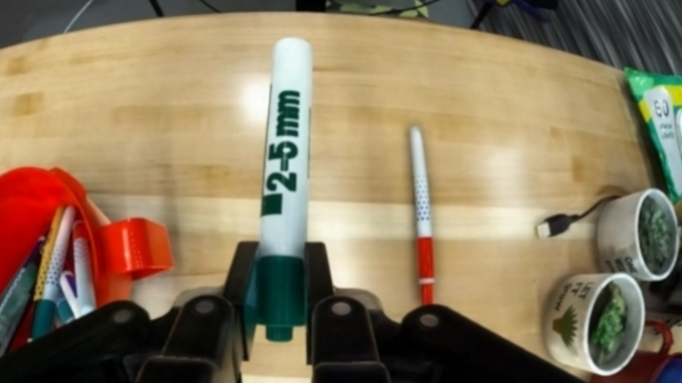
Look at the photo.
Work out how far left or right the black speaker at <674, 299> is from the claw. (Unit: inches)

Looks like 13.9 in to the right.

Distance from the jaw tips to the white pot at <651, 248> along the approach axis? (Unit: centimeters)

It's 6.8 cm.

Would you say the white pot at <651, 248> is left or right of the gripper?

Right, I think.

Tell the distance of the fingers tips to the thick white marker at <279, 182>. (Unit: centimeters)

Around 2.8 cm to the thick white marker at <279, 182>.

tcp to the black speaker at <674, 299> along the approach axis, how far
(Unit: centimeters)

Approximately 4.5 cm.

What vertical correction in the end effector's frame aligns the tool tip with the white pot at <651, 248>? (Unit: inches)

In the gripper frame, the vertical correction needed to align with the white pot at <651, 248> is 1.6 in down.

